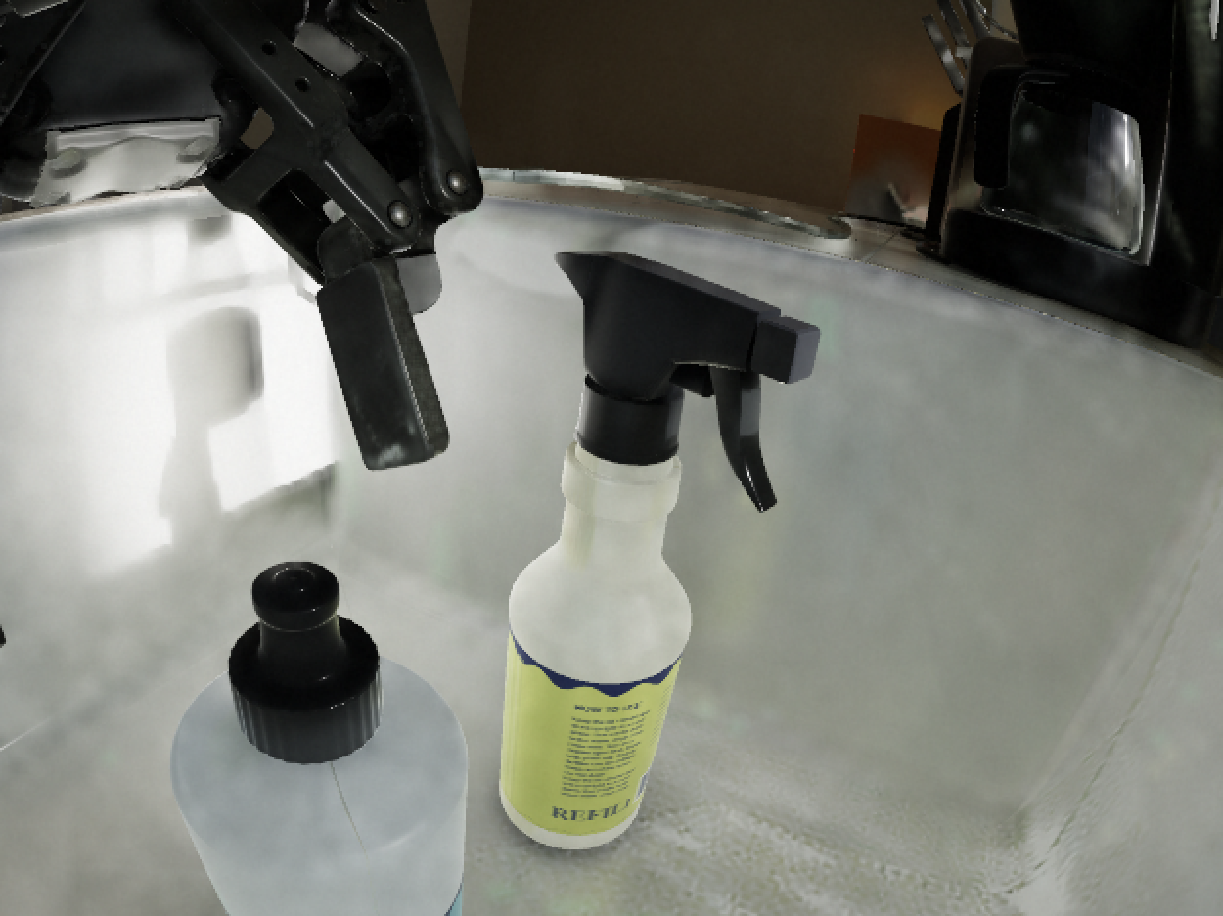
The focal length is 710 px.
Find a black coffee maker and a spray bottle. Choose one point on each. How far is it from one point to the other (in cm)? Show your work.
Black coffee maker: at (1188, 75), depth ≈ 24.1 cm
Spray bottle: at (593, 774), depth ≈ 25.7 cm
Difference across the image ≈ 46.7 cm
Depth difference = 25.7 − 24.1 = 1.6 cm
Straight-line distance = √(difference across the image² + depth difference²) = √(46.7² + 1.6²) = 46.7 cm
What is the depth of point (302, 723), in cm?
10.4
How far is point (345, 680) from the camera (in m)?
0.111
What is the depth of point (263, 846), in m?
0.099
